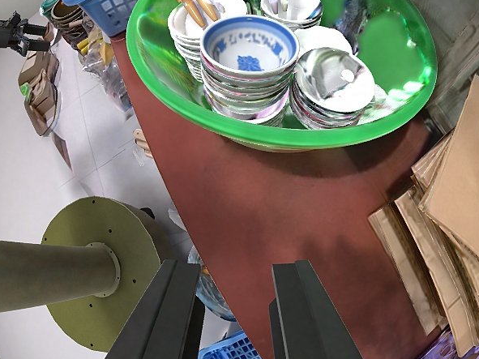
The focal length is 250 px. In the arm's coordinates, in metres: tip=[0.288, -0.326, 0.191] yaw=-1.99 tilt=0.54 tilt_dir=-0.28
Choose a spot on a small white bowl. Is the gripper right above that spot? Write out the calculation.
Small white bowl: at (179, 19)
Spot straight below the gripper: (254, 256)
Error right in the picture ~ -0.082 m
Error up in the picture ~ 0.263 m
Picture right, in the arm's axes = (cos(yaw), sin(yaw)) = (cos(-1.99), sin(-1.99)) = (-0.407, -0.913)
Picture up, in the arm's axes = (-sin(yaw), cos(yaw)) = (0.913, -0.407)
Move = error right * picture right + error up * picture up = -0.082 * (-0.407, -0.913) + 0.263 * (0.913, -0.407) = (0.273, -0.032) m
Target = tip + move = (0.288, -0.326) + (0.273, -0.032) = (0.561, -0.358) m
Length of the move = sqrt(0.273**2 + (-0.032)**2) = 0.275 m
Lined up (within 0.02 m)? 0.275 >= 0.02, so no
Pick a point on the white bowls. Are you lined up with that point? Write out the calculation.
White bowls: at (314, 83)
Spot straight below the gripper: (254, 256)
Error right in the picture ~ 0.074 m
Error up in the picture ~ 0.192 m
Picture right, in the arm's axes = (cos(yaw), sin(yaw)) = (cos(-1.99), sin(-1.99)) = (-0.407, -0.913)
Picture up, in the arm's axes = (-sin(yaw), cos(yaw)) = (0.913, -0.407)
Move = error right * picture right + error up * picture up = 0.074 * (-0.407, -0.913) + 0.192 * (0.913, -0.407) = (0.145, -0.146) m
Target = tip + move = (0.288, -0.326) + (0.145, -0.146) = (0.433, -0.472) m
Length of the move = sqrt(0.145**2 + (-0.146)**2) = 0.206 m
Lined up (within 0.02 m)? 0.206 >= 0.02, so no
